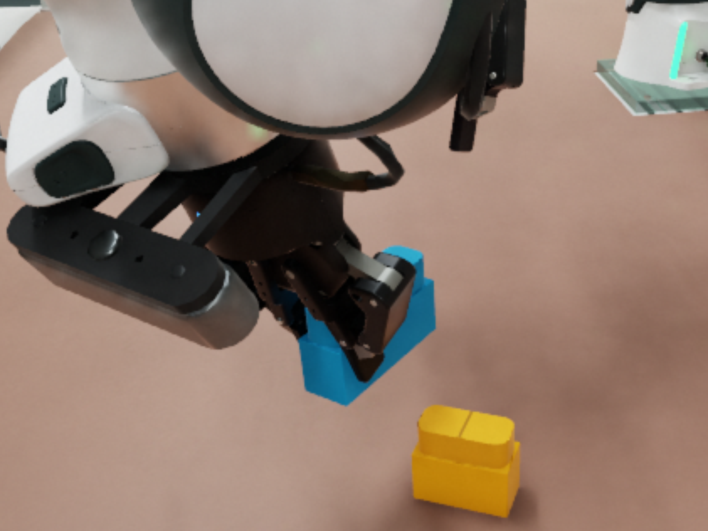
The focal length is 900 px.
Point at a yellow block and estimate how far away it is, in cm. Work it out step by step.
Pixel: (473, 469)
Edge pixels: (414, 450), (519, 470)
Apparent span = sqrt((519 - 414)^2 + (470 - 450)^2) = 107 px
Real span ≈ 6.8 cm
Depth = focal length * real span / apparent span = 900 * 6.8 / 107 = 57.2 cm
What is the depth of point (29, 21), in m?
1.656
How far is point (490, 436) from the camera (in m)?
0.550
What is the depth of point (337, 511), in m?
0.575
